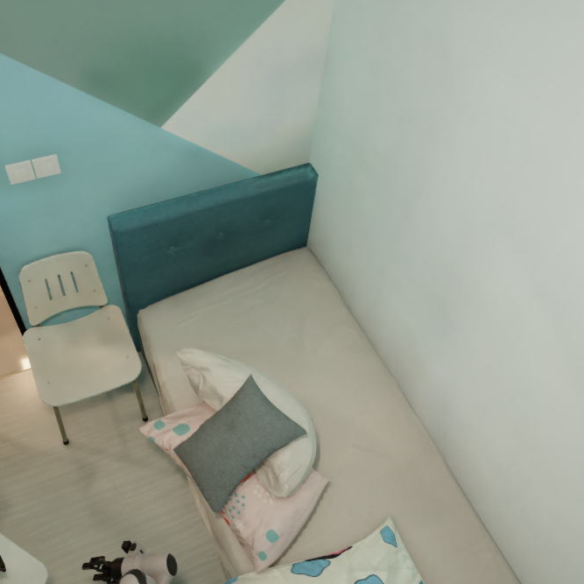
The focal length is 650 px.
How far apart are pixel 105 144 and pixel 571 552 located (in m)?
2.085

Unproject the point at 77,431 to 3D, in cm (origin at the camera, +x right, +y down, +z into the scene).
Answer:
(-100.5, 65.2, 301.2)

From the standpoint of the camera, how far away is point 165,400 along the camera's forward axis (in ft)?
8.978

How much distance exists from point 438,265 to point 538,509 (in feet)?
2.828

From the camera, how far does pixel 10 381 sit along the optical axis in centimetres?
312.8

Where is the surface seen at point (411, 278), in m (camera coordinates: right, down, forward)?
(0.447, -0.049, 2.413)

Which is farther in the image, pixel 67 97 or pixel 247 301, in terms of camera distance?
pixel 247 301

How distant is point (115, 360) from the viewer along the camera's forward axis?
2.788 metres

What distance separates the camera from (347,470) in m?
2.550

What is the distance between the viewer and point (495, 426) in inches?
86.99

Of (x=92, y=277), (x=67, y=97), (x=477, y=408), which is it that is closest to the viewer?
(x=67, y=97)

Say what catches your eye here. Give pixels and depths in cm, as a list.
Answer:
- white chair (77, 366): 276.7 cm
- grey pillow (246, 435): 226.2 cm

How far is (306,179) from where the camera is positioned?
2.817 m

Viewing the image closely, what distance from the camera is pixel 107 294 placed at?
300.5 cm

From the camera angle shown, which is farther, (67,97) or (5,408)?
(5,408)

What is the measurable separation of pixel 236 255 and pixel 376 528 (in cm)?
133.6

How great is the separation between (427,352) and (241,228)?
988 mm

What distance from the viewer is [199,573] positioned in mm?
2699
